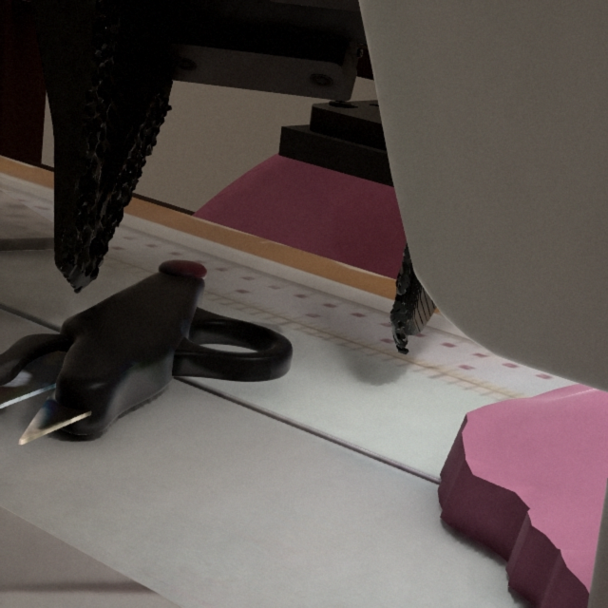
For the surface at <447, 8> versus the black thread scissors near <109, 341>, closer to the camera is the surface at <447, 8>.
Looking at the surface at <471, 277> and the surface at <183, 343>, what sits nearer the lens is the surface at <471, 277>.
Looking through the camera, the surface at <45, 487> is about 34.2 cm away.
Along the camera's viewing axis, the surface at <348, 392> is 42.0 cm out.
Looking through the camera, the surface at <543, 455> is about 33.9 cm away.
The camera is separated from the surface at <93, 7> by 43.5 cm.
